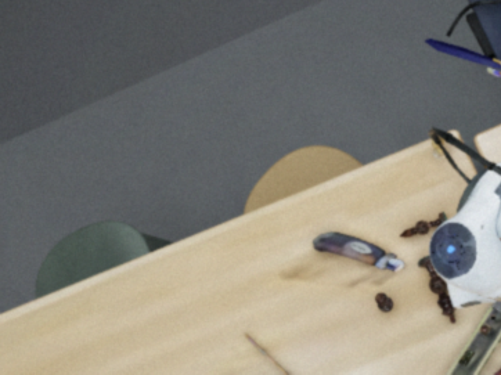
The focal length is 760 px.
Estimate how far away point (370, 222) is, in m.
1.431
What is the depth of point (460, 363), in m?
1.293
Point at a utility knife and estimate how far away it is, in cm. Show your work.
Pixel: (378, 260)
Opposite edges: (316, 238), (403, 263)
Span in pixels = sqrt((403 - 316)**2 + (263 - 238)**2) = 91 px
Real span ~ 17.0 cm
Depth = focal length * real span / span in pixels = 760 * 17.0 / 91 = 142.0 cm
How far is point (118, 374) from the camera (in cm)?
143.3
